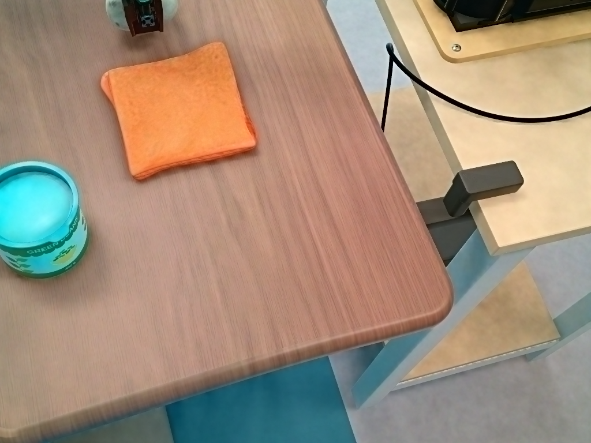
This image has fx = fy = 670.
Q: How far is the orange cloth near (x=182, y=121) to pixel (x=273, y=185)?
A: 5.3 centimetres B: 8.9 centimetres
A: B
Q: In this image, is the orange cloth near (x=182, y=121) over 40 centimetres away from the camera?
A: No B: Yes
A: B
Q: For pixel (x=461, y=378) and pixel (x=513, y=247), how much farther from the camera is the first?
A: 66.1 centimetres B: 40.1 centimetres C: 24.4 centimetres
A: A
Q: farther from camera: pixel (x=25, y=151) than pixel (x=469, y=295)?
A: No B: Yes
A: A
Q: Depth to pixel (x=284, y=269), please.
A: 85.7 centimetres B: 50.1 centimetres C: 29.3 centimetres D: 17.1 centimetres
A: B
